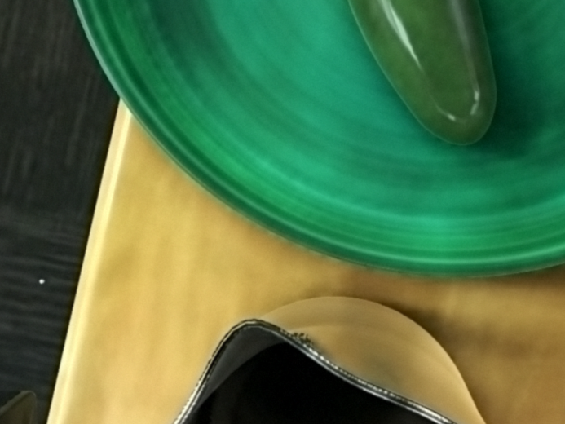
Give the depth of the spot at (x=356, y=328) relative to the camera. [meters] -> 0.140 m
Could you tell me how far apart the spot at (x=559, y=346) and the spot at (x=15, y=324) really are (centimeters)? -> 91.4 cm
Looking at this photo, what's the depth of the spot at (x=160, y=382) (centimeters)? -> 18.7 cm
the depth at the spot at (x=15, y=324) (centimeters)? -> 97.7 cm
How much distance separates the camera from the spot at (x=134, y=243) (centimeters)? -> 18.6 cm
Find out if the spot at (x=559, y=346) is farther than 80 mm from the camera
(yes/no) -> yes
